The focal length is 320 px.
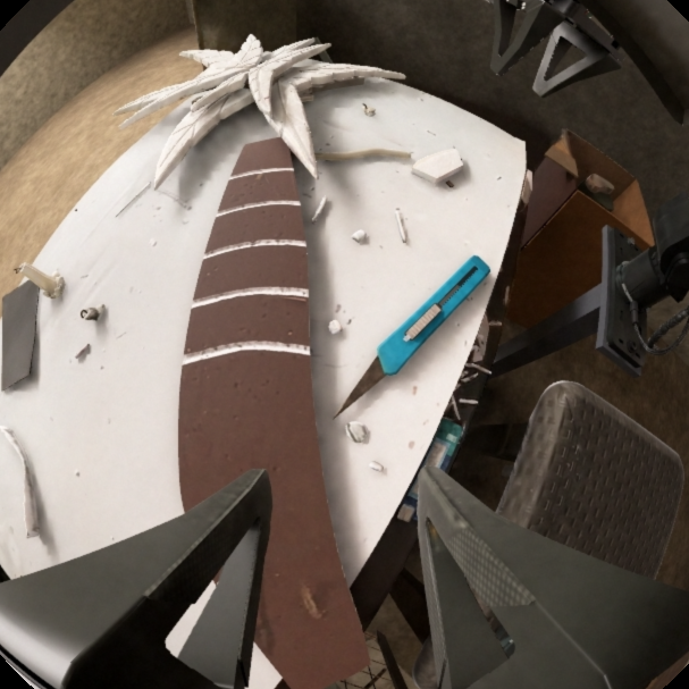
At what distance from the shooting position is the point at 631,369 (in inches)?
10.72

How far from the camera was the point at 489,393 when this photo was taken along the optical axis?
2.657ft

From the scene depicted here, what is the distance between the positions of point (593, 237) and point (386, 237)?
19.57 inches

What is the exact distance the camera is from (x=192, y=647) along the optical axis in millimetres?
46

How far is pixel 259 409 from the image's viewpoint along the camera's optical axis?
222 mm

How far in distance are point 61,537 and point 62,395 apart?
0.460 ft

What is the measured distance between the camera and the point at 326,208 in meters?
0.29

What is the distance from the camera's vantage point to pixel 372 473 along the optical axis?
0.23 metres

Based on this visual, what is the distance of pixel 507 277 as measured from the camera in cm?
31.1

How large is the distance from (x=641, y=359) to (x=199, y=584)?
0.44 metres

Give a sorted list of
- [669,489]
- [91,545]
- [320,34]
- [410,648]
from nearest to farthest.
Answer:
[91,545] → [669,489] → [410,648] → [320,34]

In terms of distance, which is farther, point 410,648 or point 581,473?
point 410,648

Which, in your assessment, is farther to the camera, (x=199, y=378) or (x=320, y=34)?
(x=320, y=34)

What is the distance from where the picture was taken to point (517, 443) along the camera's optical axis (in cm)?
35.1

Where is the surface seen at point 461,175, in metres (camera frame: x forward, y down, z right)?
(0.326, -0.199, 0.137)

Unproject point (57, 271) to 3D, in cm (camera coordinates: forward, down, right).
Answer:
(24.9, -7.9, -31.7)

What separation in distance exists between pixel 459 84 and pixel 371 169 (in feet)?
2.23

